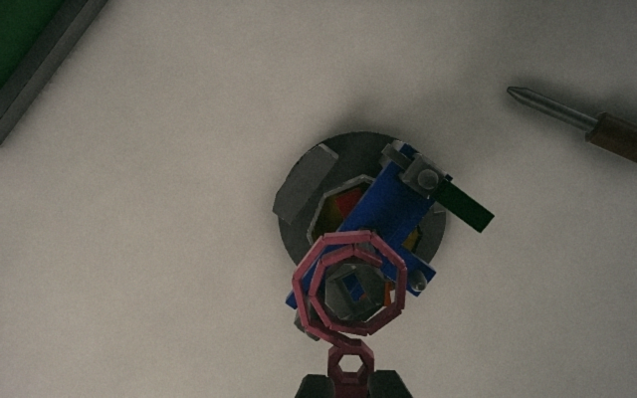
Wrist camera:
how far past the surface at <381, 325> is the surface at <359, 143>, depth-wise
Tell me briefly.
That's about 8.1 centimeters.
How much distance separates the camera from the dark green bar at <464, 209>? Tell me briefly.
The depth is 13.9 centimeters.
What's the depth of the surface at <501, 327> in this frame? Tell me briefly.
I'd say 20.6 centimeters.
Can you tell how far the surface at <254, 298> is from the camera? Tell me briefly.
Somewhere near 20.9 centimeters.
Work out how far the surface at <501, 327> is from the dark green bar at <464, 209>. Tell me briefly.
Roughly 9.1 centimeters.
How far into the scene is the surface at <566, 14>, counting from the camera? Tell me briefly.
It's 18.7 centimeters away.
